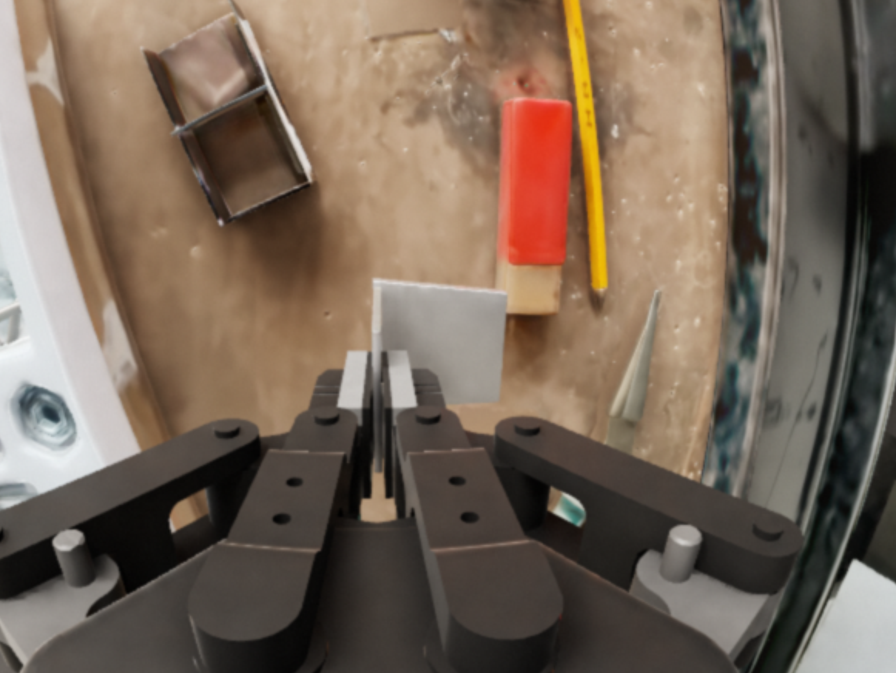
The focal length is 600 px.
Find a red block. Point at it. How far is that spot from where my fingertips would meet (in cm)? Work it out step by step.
Where the fingertips would meet: at (377, 396), depth ≈ 15.0 cm
Red block: at (548, 176), depth ≈ 24.3 cm
Forward = object depth - fingertip depth = 24.3 - 15.0 = 9.3 cm
Right of the fingertips ≈ 7.1 cm
Down from the fingertips ≈ -7.4 cm
Total distance = √(forward² + right² + down²) = √(9.3² + 7.1² + (-7.4)²) = 13.8 cm
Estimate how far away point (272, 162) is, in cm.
26.3
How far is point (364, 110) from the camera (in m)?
0.261
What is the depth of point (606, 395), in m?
0.295
